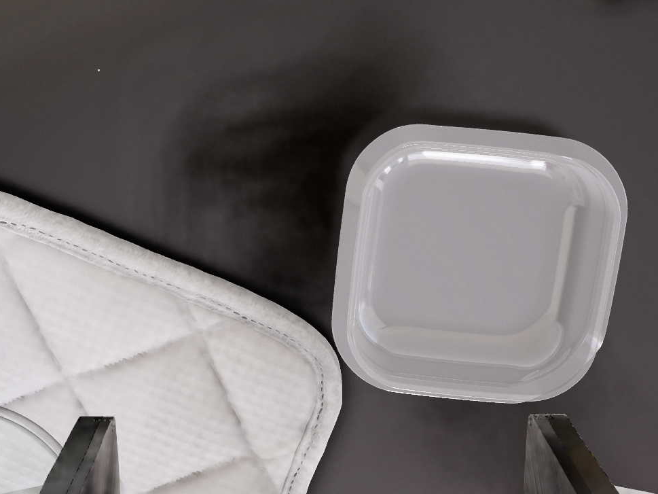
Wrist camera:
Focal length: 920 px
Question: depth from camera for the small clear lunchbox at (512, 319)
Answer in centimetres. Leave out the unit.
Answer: 33.8

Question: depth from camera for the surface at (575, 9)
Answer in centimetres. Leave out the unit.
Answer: 31.2

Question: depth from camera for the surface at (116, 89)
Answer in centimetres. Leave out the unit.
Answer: 31.6

